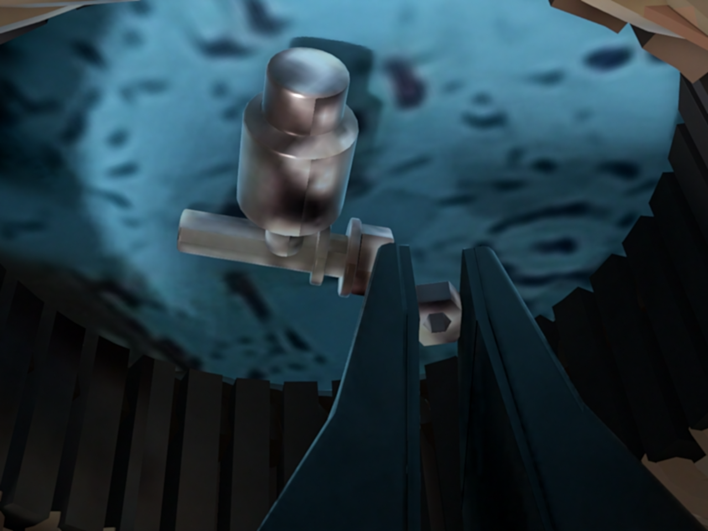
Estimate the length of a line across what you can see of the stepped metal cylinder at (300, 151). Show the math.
Physical size: about 1.1 cm
Edges: (240, 147), (352, 156)
Apparent size = sqrt((352 - 240)^2 + (156 - 147)^2) = 112 px
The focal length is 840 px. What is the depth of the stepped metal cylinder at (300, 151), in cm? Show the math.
Distance from the camera = focal length * physical size / apparent size = 840 * 1.1 / 112 = 8.3 cm
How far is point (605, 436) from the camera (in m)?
0.063
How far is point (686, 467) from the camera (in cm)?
8.9
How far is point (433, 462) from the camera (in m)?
0.117
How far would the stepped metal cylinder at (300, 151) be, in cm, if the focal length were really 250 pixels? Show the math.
Distance from the camera = focal length * physical size / apparent size = 250 * 1.1 / 112 = 2.5 cm
